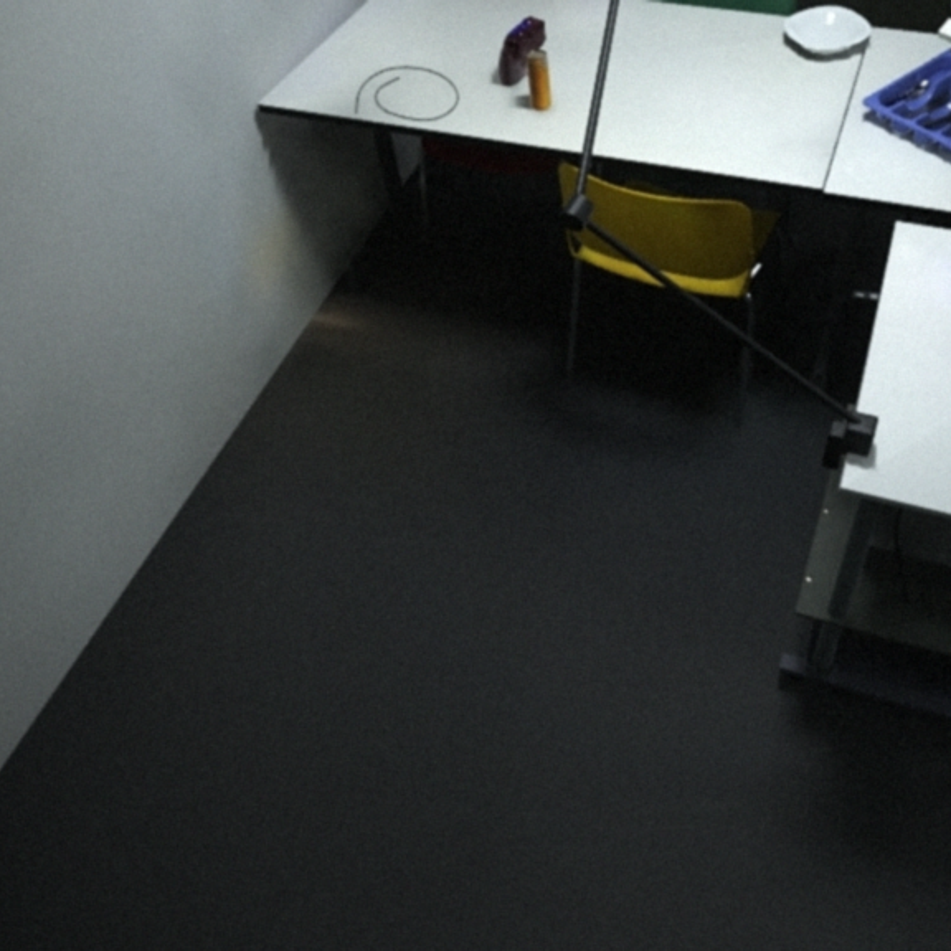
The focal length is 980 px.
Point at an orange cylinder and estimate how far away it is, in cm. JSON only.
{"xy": [539, 86], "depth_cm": 242.9}
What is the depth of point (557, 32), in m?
2.723
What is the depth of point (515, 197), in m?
3.470
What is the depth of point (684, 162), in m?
2.316
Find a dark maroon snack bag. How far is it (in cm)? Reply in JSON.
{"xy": [510, 58], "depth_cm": 250.0}
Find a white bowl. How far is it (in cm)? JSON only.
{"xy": [801, 27], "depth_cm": 263.2}
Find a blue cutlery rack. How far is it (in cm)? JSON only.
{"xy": [950, 81], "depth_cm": 240.9}
